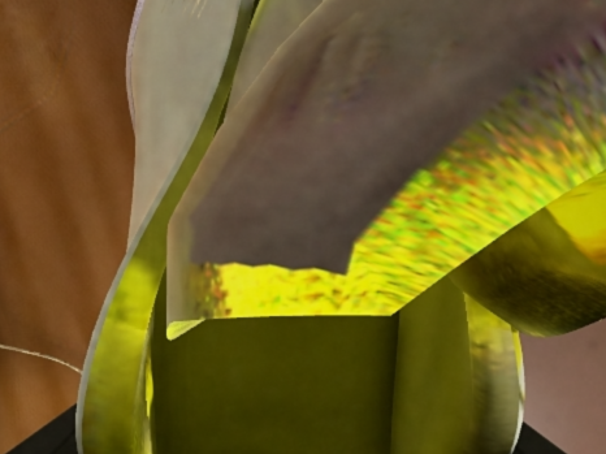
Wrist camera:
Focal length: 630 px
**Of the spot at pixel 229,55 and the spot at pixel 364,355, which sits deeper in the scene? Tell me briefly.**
Probably the spot at pixel 364,355.

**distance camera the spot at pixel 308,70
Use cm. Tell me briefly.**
That's 3.8cm.

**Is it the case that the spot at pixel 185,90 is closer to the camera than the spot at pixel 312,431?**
yes

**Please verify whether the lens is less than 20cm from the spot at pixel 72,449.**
yes

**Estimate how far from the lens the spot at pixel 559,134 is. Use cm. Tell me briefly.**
The spot at pixel 559,134 sits about 2.8cm away.

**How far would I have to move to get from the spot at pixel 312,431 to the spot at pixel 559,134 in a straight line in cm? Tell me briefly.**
approx 13.4cm

